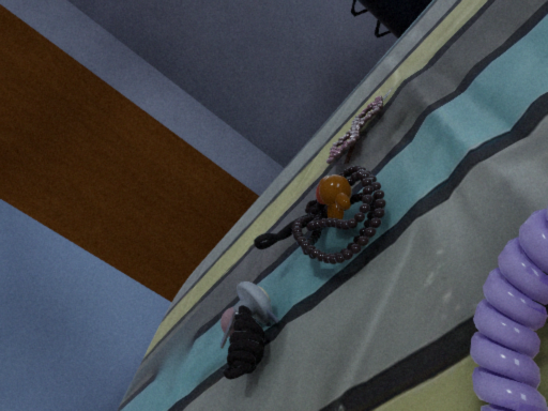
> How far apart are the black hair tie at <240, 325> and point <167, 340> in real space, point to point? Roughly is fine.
My estimate is 8 inches.
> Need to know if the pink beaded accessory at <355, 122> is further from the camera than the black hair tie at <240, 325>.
Yep.
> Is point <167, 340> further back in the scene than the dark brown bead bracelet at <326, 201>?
Yep.
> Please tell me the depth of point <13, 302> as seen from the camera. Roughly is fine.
I'd estimate 26 inches.
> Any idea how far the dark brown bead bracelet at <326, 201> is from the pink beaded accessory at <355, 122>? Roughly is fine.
Best guess: 4 inches.
